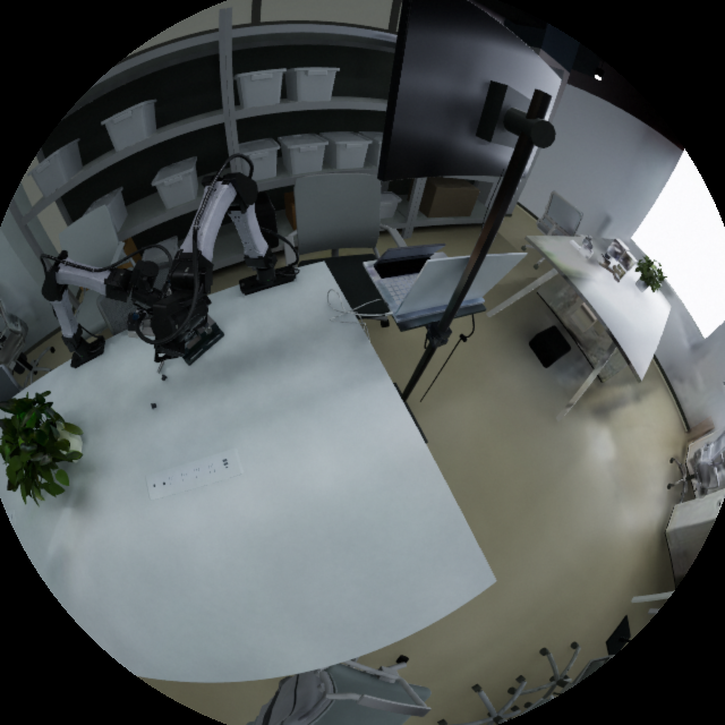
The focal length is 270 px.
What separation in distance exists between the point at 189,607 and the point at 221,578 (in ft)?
0.487

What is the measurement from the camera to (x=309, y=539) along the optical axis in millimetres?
504

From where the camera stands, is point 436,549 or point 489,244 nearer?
point 489,244

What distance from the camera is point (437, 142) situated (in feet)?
1.004

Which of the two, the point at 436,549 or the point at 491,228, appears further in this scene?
the point at 436,549

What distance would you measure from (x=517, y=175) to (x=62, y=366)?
5.120ft

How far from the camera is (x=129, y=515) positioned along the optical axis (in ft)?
1.433

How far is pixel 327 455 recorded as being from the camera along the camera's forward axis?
0.610 meters

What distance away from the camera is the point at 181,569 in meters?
0.405

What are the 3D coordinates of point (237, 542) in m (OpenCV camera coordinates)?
(-0.291, 0.418, 0.474)

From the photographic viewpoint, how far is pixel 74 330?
0.512 metres

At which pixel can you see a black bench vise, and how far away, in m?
(196, 346), 0.700 m

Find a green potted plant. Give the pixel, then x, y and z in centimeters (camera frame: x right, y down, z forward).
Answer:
(71, 438), at (-90.1, 23.7, 44.3)

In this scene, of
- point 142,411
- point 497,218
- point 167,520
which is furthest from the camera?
point 142,411

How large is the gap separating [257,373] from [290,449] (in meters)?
0.233

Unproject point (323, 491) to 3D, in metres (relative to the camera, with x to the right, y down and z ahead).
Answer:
(-0.091, 0.299, 0.566)

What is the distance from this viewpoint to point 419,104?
0.769ft

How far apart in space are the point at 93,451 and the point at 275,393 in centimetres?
66.7

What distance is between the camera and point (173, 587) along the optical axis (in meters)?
0.371
